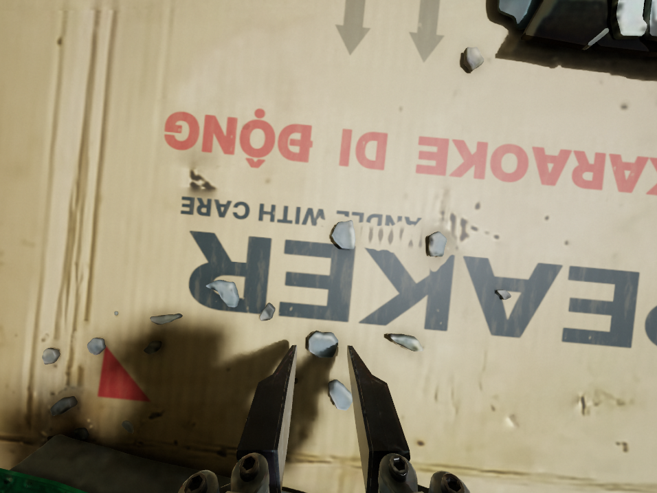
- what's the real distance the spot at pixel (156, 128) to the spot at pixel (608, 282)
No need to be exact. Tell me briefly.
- Close to 29 centimeters.
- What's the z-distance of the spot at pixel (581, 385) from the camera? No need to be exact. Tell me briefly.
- 15 centimeters, roughly.
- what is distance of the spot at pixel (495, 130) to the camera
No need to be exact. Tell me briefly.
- Roughly 15 centimeters.
